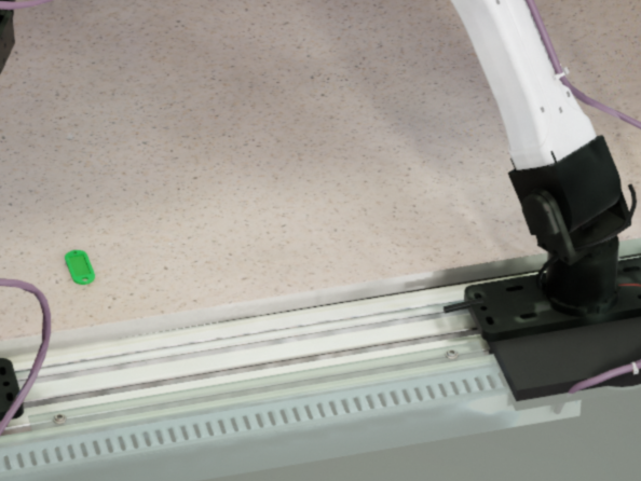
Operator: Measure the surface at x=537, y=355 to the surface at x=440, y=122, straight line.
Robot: 0.37 m
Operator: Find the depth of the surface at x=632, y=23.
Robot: 3.12 m
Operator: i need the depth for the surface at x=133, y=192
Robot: 2.89 m
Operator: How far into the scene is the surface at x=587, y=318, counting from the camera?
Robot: 2.72 m
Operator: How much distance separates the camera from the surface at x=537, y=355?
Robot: 2.69 m
